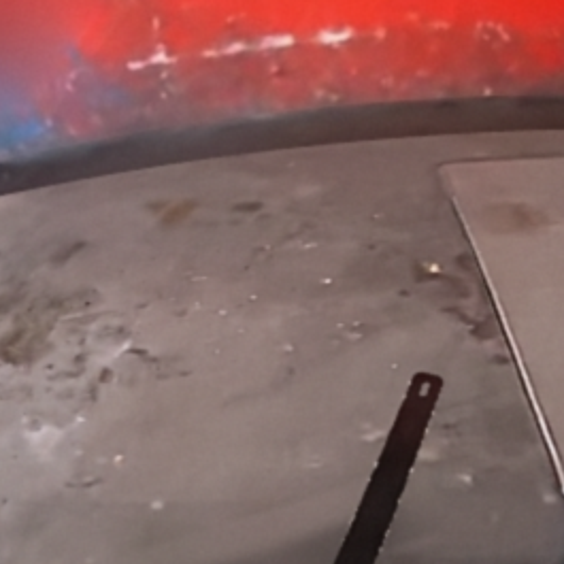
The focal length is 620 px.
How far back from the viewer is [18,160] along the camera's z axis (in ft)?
4.023

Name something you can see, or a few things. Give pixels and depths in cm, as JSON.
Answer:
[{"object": "metal saw blade", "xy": [401, 452], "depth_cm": 38.0}]

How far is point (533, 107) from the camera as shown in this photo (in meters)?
1.114

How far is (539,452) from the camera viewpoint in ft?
1.185

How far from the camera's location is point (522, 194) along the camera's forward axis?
57.0 cm

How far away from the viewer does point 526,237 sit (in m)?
0.520

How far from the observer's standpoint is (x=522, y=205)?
55.7 cm

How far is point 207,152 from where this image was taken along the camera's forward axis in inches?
43.65
